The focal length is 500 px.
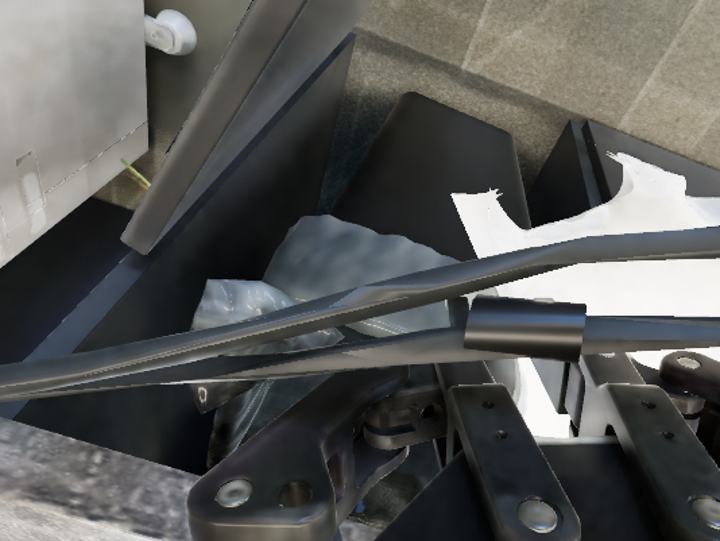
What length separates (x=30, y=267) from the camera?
43.96 inches

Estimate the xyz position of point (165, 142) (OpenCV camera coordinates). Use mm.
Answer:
(-420, -281, 1158)

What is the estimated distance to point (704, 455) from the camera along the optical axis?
7.7 centimetres

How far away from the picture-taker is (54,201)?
886mm

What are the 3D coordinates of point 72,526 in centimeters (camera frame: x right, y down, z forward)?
(-13.0, 11.7, 24.3)

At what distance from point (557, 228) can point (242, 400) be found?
1.499ft

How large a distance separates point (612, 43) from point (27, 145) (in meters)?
0.922

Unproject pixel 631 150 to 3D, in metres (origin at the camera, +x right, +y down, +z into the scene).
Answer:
(0.468, -0.207, 0.814)

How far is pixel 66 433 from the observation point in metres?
0.365

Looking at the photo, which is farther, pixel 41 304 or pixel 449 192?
pixel 41 304

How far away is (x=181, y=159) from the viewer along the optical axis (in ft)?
1.056

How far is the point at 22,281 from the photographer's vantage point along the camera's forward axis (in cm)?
108.8

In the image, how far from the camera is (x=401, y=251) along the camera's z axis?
19.60 inches

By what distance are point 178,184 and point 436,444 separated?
0.267m

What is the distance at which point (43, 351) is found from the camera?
13.01 inches

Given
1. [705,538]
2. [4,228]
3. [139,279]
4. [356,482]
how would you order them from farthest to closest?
[4,228] > [139,279] > [356,482] > [705,538]

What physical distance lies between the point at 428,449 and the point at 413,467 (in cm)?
3.6

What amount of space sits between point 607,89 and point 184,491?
90.7cm

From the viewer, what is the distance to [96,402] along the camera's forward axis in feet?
1.289

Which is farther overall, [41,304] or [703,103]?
[41,304]

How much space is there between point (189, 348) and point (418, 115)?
0.839m

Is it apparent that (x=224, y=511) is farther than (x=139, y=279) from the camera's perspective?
No

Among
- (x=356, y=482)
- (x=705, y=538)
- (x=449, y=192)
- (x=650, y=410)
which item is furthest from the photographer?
(x=449, y=192)
